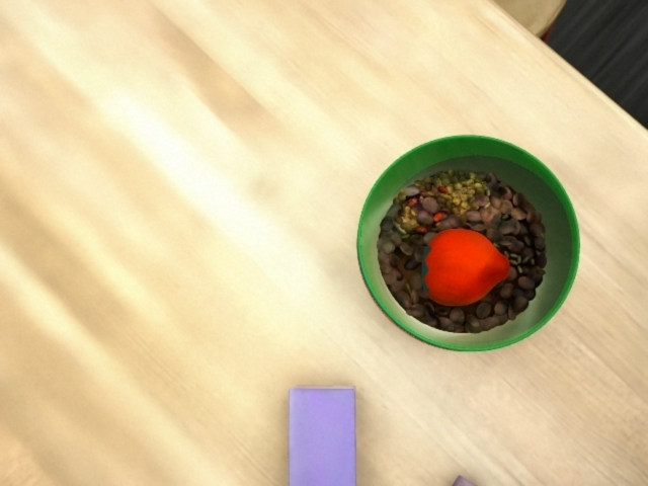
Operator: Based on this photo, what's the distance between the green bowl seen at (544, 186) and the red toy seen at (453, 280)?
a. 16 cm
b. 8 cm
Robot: b
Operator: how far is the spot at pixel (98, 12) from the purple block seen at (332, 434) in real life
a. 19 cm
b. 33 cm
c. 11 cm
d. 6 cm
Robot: b
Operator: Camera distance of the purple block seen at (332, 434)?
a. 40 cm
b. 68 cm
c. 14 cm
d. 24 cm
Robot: a
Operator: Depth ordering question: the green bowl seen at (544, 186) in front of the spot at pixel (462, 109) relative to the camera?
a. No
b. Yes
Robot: b
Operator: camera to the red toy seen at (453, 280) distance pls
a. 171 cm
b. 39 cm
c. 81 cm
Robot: b
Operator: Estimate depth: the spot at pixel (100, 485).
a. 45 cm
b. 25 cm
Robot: a
